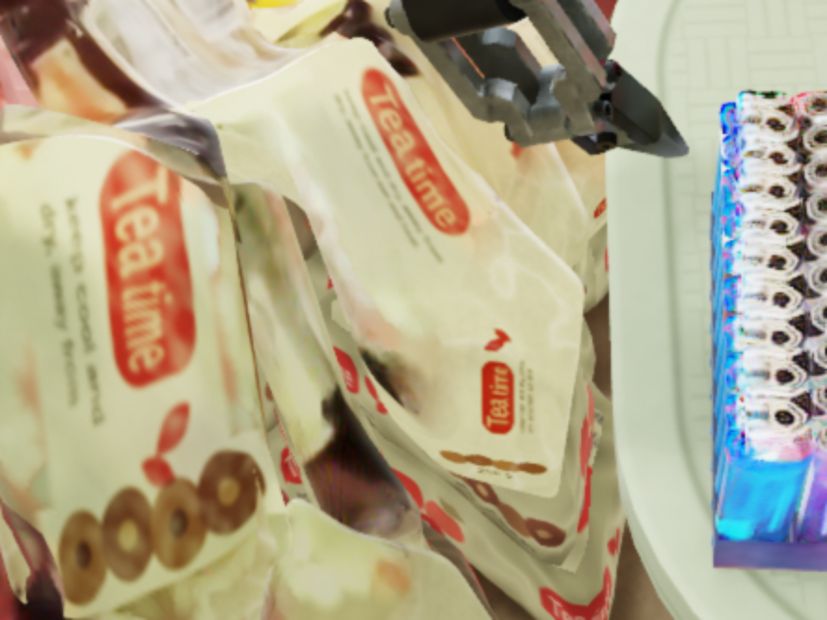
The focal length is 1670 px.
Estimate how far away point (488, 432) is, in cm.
78.1
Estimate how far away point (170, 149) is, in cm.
71.5
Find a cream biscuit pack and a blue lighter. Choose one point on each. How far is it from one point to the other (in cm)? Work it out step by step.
Cream biscuit pack: pixel (485, 363), depth ≈ 79.0 cm
Blue lighter: pixel (777, 460), depth ≈ 45.4 cm
Gap in the image plane ≈ 9.7 cm
Depth gap = 79.0 - 45.4 = 33.6 cm
Distance = √(gap in the image plane² + depth gap²) = √(9.7² + 33.6²) = 35.0 cm
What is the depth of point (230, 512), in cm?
75.3
